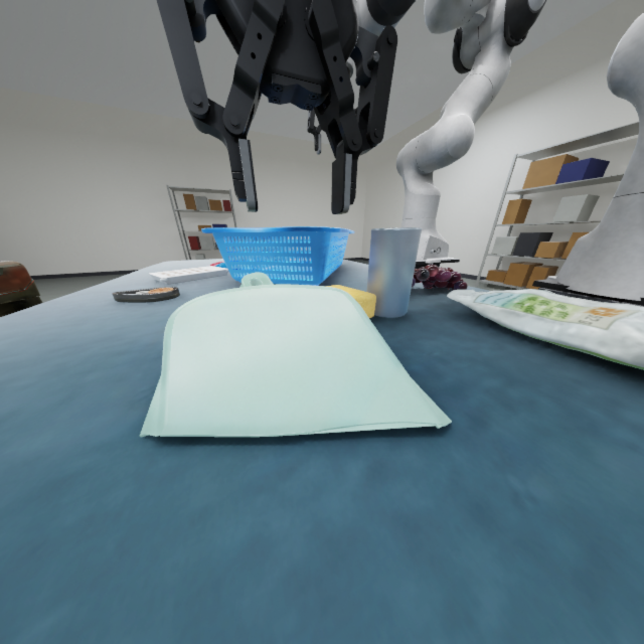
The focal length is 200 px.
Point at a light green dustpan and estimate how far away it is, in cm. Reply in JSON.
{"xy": [247, 384], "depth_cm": 10.5}
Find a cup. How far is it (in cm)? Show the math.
Pixel: (398, 242)
Opposite edges: (389, 317), (396, 227)
Span in the image = √((396 - 389)² + (317 - 227)²) = 90 px
True span ≈ 9.8 cm
Depth = focal length · true span / span in the image = 200 · 9.8 / 90 = 21.8 cm
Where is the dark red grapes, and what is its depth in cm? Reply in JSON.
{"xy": [438, 276], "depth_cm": 30.8}
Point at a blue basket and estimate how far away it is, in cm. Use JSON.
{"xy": [323, 245], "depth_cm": 34.0}
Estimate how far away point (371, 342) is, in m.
0.12
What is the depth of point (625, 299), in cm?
29.3
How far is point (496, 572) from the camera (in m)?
0.06
